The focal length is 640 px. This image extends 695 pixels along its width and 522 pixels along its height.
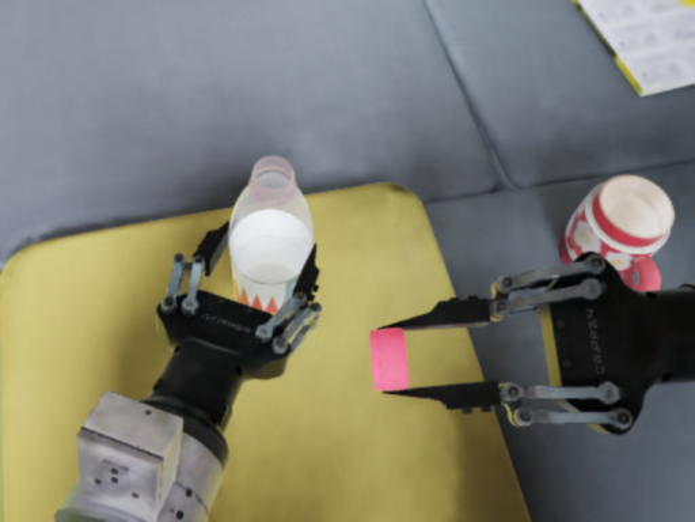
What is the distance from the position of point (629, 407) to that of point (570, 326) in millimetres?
47

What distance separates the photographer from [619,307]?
0.329 m

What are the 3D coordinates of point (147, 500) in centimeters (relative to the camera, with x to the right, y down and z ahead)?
(-9.3, 11.2, 29.9)

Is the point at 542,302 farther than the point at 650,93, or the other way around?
the point at 650,93

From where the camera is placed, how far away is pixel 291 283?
50.5 centimetres

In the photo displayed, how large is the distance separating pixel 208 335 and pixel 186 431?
3.22 inches

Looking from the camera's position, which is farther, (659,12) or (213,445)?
(659,12)

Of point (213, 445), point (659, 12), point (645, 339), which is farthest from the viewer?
point (659, 12)

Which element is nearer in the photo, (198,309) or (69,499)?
(69,499)

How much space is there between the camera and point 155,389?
14.95 inches

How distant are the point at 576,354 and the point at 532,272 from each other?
4.6cm

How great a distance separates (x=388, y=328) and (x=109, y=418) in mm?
144

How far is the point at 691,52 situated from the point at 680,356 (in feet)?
2.486

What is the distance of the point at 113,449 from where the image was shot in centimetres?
27.8

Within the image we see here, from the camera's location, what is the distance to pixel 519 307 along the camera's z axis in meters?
0.328

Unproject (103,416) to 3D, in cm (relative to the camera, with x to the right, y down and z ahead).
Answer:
(-10.8, 6.9, 28.5)

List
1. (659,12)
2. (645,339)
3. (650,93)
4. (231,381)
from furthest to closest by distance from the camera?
(659,12) → (650,93) → (231,381) → (645,339)

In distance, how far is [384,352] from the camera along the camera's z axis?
32.4 centimetres

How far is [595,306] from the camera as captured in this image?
1.083ft

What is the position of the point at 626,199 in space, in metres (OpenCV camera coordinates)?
(0.311, -0.069, 0.714)

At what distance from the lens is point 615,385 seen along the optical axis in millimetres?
315

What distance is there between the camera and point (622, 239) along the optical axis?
2.131ft

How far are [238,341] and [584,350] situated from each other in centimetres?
21.3
